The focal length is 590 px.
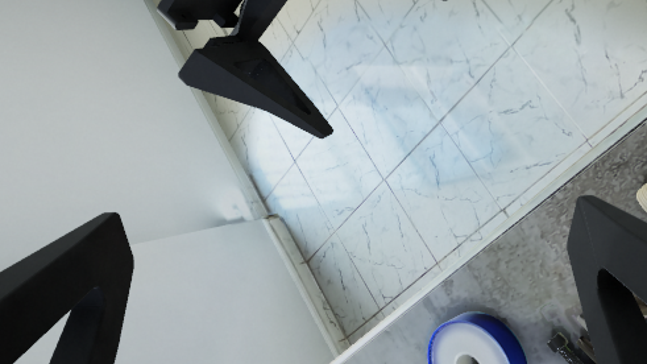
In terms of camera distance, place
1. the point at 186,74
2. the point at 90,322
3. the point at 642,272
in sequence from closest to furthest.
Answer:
1. the point at 642,272
2. the point at 90,322
3. the point at 186,74

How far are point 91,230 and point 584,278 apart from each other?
0.091 m

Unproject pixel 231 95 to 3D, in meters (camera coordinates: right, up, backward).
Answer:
(-0.046, 0.044, -0.299)

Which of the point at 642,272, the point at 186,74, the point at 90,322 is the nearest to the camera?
the point at 642,272

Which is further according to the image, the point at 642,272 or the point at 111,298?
the point at 111,298

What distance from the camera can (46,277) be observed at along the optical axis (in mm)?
92

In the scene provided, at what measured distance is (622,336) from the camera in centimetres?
10.1

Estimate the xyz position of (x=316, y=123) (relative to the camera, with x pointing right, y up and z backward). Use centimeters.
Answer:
(-0.3, 3.1, -31.0)

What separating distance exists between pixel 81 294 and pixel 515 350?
1.451 ft

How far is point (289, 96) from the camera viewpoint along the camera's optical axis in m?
0.324

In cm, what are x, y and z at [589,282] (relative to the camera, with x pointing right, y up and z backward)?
(5.0, -1.9, -10.9)

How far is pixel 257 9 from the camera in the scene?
1.060 ft

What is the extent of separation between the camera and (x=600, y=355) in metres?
0.107

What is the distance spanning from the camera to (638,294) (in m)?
0.091

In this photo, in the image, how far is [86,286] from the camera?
10.4 centimetres

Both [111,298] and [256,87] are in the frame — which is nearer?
[111,298]

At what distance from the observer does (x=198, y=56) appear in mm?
290

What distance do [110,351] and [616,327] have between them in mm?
91

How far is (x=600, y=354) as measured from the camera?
4.21 inches

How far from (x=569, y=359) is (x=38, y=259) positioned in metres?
0.437

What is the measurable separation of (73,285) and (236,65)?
0.223 metres

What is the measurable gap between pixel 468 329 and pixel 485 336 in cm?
1.7
